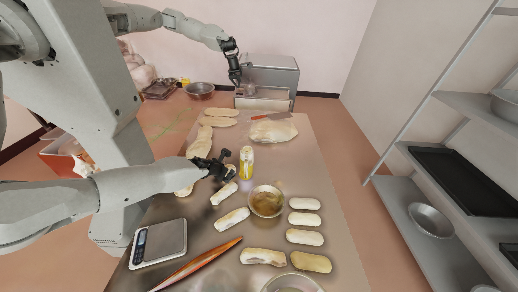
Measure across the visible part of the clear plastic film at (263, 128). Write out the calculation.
Real size ≈ 34.4 cm
Endpoints: (240, 128), (290, 129)
Size in the image = √((290 - 240)² + (129 - 128)²) = 50 px
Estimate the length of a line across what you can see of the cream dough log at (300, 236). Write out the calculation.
Real size ≈ 14.3 cm
Endpoints: (285, 234), (323, 239)
Size in the image = √((323 - 285)² + (239 - 234)²) = 38 px
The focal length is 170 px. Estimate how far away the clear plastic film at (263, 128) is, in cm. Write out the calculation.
Distance = focal length × real size / size in the image = 170 × 34.4 / 50 = 117.0 cm
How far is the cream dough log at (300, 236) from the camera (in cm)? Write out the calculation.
Distance = focal length × real size / size in the image = 170 × 14.3 / 38 = 64.0 cm
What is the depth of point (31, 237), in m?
0.309
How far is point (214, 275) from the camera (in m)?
0.572
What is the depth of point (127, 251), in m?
0.608
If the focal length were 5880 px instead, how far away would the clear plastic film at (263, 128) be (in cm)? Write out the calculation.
Distance = focal length × real size / size in the image = 5880 × 34.4 / 50 = 4045.4 cm
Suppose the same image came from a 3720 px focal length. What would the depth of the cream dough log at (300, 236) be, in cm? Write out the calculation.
Distance = focal length × real size / size in the image = 3720 × 14.3 / 38 = 1399.9 cm
